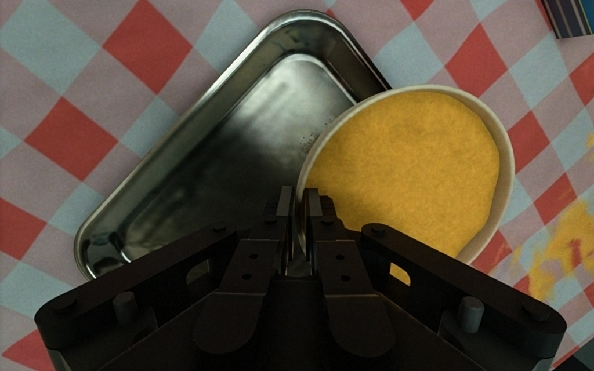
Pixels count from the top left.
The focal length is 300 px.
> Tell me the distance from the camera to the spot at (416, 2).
20.8 cm
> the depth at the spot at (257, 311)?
6.1 cm
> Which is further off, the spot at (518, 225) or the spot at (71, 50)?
the spot at (518, 225)
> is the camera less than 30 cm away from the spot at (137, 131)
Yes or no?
yes
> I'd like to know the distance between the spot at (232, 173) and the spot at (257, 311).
17.0 cm
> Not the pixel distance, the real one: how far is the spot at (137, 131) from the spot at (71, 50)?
5.8 cm
